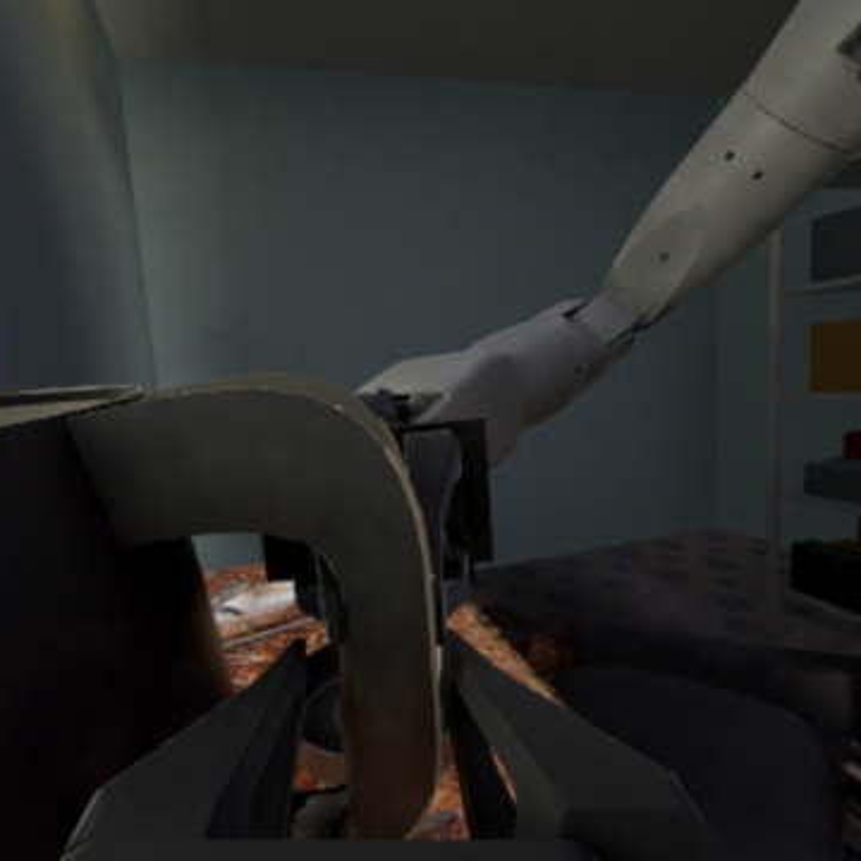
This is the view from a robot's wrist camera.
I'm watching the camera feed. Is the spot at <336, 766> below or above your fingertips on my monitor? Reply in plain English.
In the frame, the spot at <336, 766> is below the fingertips.
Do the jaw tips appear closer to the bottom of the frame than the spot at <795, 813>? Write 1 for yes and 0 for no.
0.
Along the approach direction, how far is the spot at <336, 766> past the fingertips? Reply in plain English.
Ignoring sideways offset, the spot at <336, 766> is ahead of the fingertips along the tool axis by 13.0 cm.
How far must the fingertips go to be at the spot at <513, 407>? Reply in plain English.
Right now, the spot at <513, 407> is 29.5 cm from the gripper tips.
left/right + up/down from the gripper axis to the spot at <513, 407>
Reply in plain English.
To line the gripper up with the spot at <513, 407> in its own frame, it should move 12.1 cm to the right and 1.6 cm up.
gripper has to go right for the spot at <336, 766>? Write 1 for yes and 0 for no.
0
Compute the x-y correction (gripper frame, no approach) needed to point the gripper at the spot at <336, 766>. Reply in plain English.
The in-plane displacement from the gripper axis to the spot at <336, 766> amounts to 2.1 cm to the left and 19.7 cm down.
